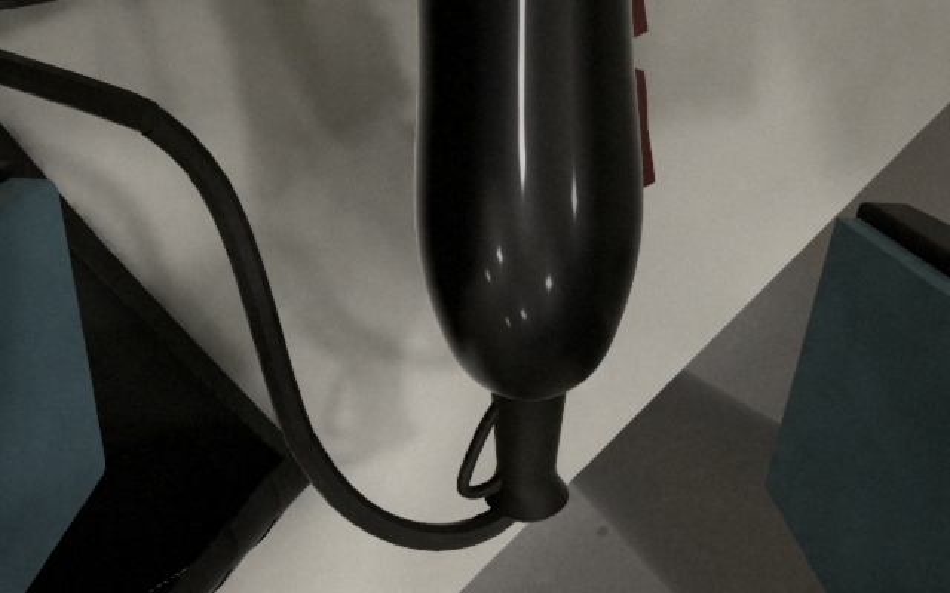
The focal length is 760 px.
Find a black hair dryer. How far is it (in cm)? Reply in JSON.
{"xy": [517, 227], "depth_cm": 12.2}
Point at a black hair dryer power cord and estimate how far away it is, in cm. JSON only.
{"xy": [270, 346], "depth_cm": 13.6}
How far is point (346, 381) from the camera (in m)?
0.216
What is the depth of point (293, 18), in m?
0.192
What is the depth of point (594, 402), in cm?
23.9
